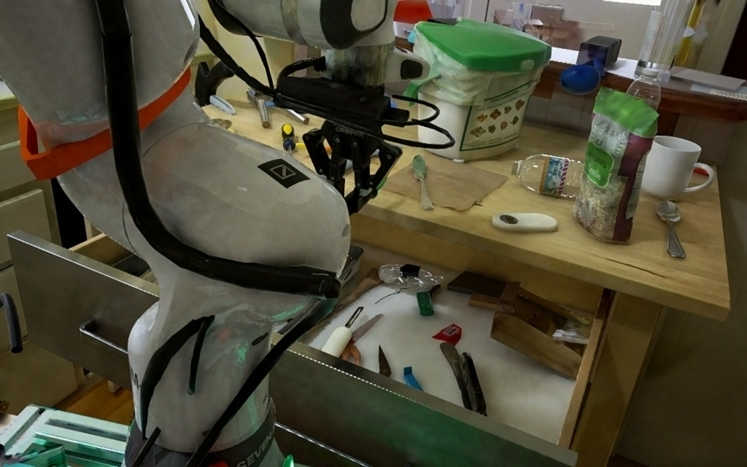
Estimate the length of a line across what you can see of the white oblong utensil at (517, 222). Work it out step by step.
Physical span ≈ 10.3 cm
Edge pixels: (492, 222), (556, 222)
Apparent span = 556 - 492 = 64 px
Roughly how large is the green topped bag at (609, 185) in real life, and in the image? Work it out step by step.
Physical span ≈ 21.4 cm
Edge pixels: (598, 238), (630, 95)
Apparent span = √((630 - 598)² + (238 - 95)²) = 147 px
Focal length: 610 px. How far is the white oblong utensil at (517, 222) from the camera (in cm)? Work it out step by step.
Distance = focal length · physical span / apparent span = 610 · 10.3 / 64 = 98.2 cm
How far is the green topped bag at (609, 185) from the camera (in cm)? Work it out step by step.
Distance = focal length · physical span / apparent span = 610 · 21.4 / 147 = 88.8 cm
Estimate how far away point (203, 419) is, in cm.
46.1
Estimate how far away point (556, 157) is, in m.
1.053
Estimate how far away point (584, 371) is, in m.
0.792
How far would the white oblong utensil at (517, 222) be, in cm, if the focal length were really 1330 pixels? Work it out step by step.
Distance = focal length · physical span / apparent span = 1330 · 10.3 / 64 = 214.0 cm
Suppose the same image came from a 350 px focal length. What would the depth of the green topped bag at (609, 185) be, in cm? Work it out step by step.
Distance = focal length · physical span / apparent span = 350 · 21.4 / 147 = 51.0 cm
